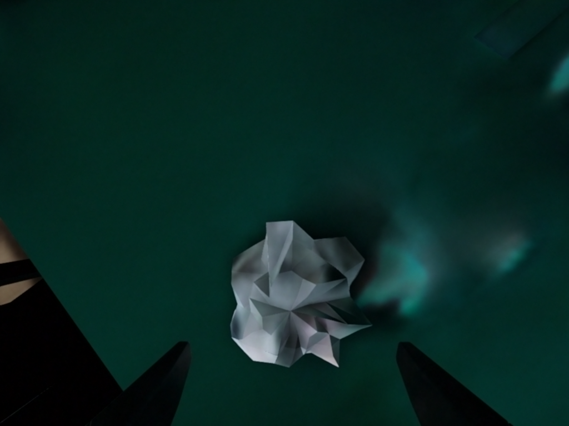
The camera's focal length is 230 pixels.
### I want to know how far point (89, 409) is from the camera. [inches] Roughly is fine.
29 in

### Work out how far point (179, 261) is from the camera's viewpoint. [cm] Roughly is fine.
16 cm

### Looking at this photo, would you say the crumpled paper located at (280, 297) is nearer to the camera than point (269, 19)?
yes

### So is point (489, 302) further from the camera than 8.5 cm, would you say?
yes

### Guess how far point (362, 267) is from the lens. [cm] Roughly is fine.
16 cm

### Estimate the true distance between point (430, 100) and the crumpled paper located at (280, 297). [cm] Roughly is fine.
16 cm

